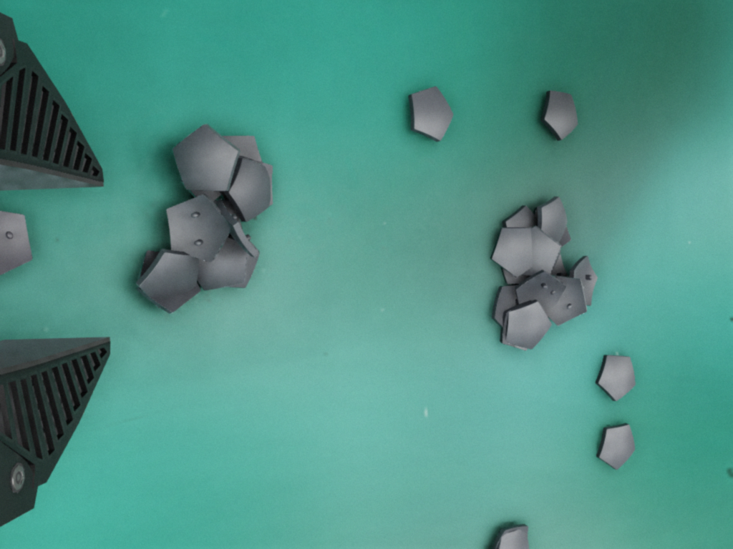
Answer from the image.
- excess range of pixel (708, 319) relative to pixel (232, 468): 11.4 centimetres
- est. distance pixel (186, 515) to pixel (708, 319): 25.1 centimetres
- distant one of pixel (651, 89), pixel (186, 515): pixel (651, 89)
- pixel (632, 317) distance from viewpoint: 35.0 centimetres
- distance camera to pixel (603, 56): 33.9 centimetres
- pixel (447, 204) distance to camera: 30.1 centimetres
